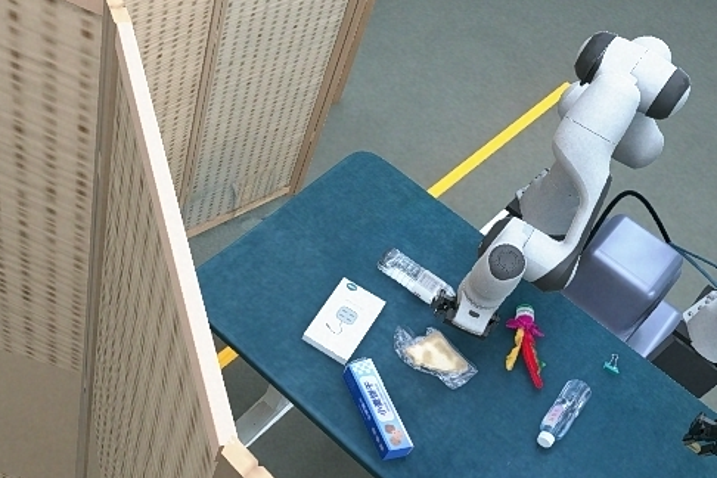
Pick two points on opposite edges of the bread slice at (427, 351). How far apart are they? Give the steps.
Physical size ≈ 18.6 cm
Endpoints: (401, 325), (461, 385)
Size in the image = √((461 - 401)² + (385 - 325)²) = 85 px
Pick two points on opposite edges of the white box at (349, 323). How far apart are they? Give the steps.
Physical size ≈ 11.2 cm
Endpoints: (323, 306), (365, 334)
Size in the image = √((365 - 323)² + (334 - 306)²) = 50 px
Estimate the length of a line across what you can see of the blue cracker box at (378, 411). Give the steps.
Physical size ≈ 22.0 cm
Endpoints: (354, 360), (399, 457)
Size in the image = √((399 - 354)² + (457 - 360)²) = 107 px
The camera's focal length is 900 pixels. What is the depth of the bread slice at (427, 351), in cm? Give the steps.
Depth = focal length × physical size / size in the image = 900 × 18.6 / 85 = 196.9 cm
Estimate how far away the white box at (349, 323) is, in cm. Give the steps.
Depth = focal length × physical size / size in the image = 900 × 11.2 / 50 = 201.6 cm
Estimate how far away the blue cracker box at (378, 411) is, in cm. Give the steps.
Depth = focal length × physical size / size in the image = 900 × 22.0 / 107 = 185.0 cm
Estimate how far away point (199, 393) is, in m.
0.740
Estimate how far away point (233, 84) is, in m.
2.488
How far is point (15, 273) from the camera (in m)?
1.494
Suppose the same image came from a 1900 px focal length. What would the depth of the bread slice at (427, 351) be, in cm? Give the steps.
Depth = focal length × physical size / size in the image = 1900 × 18.6 / 85 = 415.8 cm
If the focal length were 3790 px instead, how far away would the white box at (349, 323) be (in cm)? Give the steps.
Depth = focal length × physical size / size in the image = 3790 × 11.2 / 50 = 849.0 cm
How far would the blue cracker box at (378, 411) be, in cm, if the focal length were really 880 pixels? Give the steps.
Depth = focal length × physical size / size in the image = 880 × 22.0 / 107 = 180.9 cm
